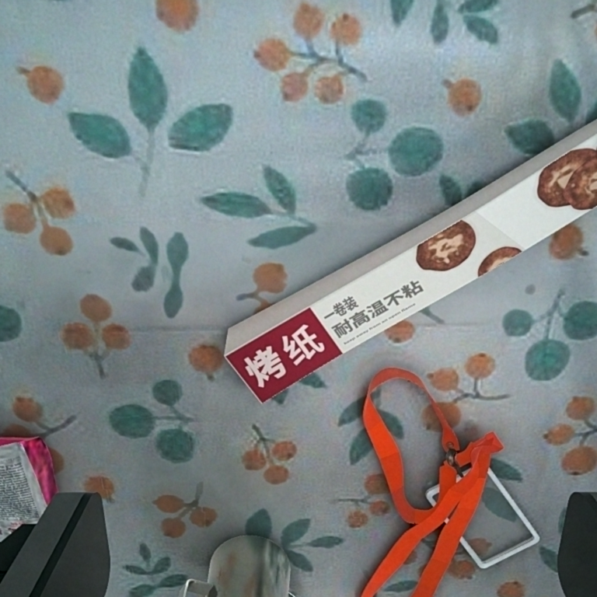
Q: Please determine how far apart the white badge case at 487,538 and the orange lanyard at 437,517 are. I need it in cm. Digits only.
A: 5.8
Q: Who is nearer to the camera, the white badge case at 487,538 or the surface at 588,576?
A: surface at 588,576
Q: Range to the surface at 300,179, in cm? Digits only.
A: 39.5
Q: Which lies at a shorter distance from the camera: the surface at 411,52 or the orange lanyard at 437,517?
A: surface at 411,52
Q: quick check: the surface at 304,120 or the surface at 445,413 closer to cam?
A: surface at 304,120
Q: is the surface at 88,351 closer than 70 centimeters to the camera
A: yes
